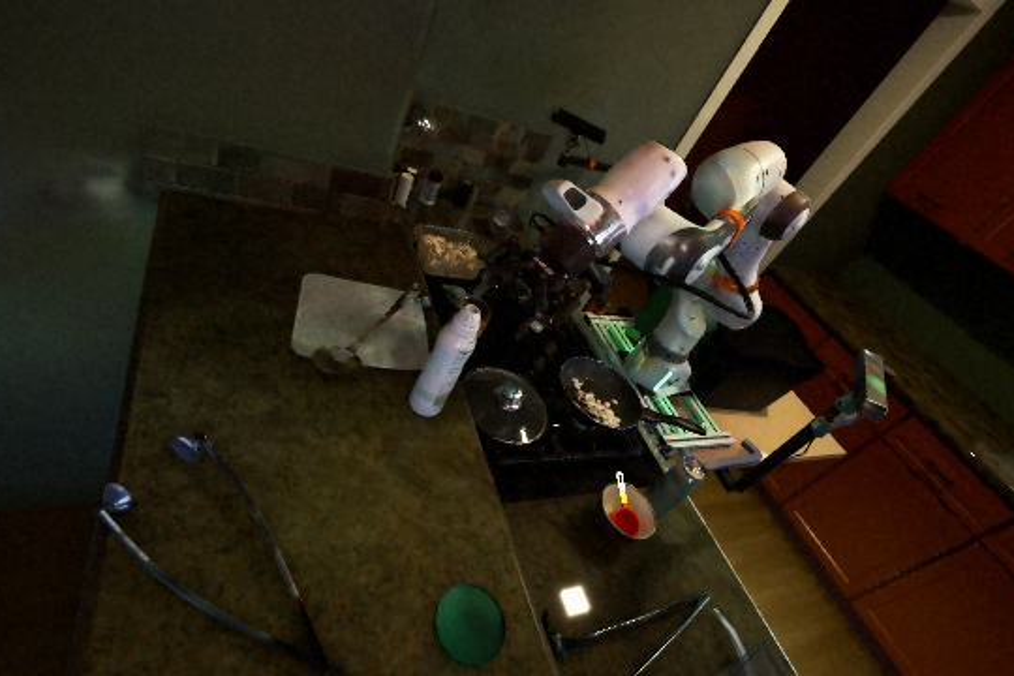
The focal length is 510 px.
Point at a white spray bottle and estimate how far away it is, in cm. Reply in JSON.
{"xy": [455, 346], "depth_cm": 67.9}
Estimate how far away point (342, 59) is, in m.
0.86
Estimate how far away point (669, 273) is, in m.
0.73
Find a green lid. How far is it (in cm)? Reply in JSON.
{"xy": [470, 631], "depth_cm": 57.8}
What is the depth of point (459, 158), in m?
1.61
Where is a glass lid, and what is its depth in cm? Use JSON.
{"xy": [492, 397], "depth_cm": 98.4}
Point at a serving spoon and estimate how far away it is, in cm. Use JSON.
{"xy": [337, 367], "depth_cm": 76.5}
